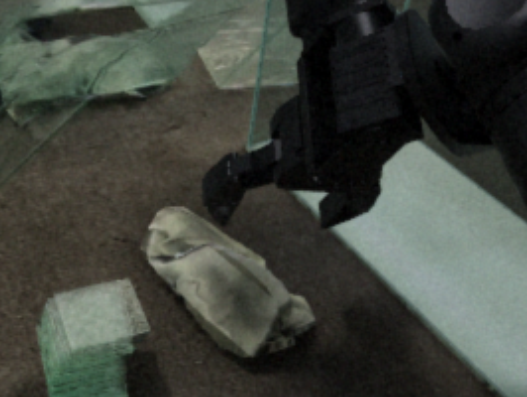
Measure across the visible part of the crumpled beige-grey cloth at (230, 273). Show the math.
True size ≈ 9.8 cm
Opposite edges: (192, 314), (251, 252)
Size in pixels = √((251 − 192)² + (314 − 252)²) = 86 px
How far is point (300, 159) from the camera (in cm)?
52.4
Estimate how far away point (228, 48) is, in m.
1.240
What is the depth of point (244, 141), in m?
1.042
